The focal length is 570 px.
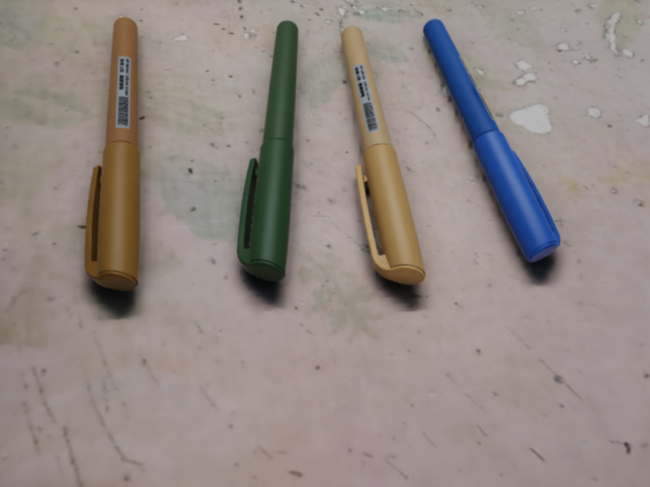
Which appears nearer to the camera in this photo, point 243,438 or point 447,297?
point 243,438

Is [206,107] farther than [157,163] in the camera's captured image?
Yes

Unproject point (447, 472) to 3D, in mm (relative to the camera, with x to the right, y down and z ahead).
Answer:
(35, 66, 164)

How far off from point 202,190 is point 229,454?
0.097 meters

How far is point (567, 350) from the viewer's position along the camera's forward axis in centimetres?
19.1

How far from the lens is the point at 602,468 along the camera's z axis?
0.555 ft

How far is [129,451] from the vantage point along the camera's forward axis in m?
0.158

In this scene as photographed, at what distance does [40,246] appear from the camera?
19.2 centimetres

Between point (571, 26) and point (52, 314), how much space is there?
28.4 cm

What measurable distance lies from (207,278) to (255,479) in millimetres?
67

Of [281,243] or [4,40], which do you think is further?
[4,40]

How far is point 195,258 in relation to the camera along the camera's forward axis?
0.642 ft

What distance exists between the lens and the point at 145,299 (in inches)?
7.27

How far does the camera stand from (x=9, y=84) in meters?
0.233

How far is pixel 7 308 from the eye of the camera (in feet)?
0.584

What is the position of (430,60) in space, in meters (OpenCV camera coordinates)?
(0.050, -0.087, 0.272)

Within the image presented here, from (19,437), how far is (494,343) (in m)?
0.145

